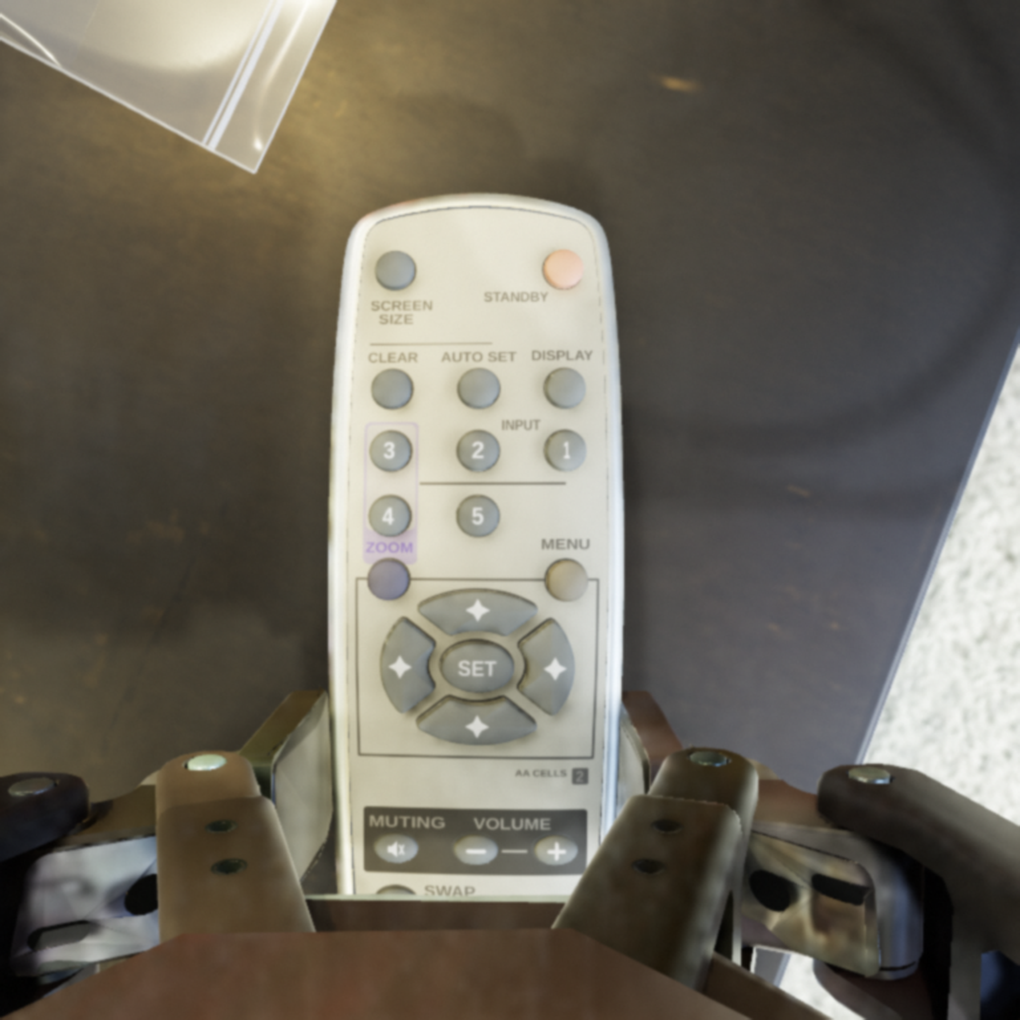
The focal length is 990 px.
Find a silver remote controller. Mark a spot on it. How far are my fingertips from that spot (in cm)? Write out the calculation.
Where the fingertips would meet: pixel (473, 743), depth ≈ 17.3 cm
Silver remote controller: pixel (482, 685), depth ≈ 15.3 cm
Ahead = object depth - fingertip depth = 15.3 - 17.3 = -2.0 cm
Right of the fingertips ≈ 0.2 cm
Down from the fingertips ≈ -1.4 cm
Straight-line distance = √(ahead² + right² + down²) = √((-2.0)² + 0.2² + (-1.4)²) = 2.4 cm
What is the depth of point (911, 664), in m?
0.612
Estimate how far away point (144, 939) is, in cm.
11.9
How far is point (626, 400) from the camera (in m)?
0.212
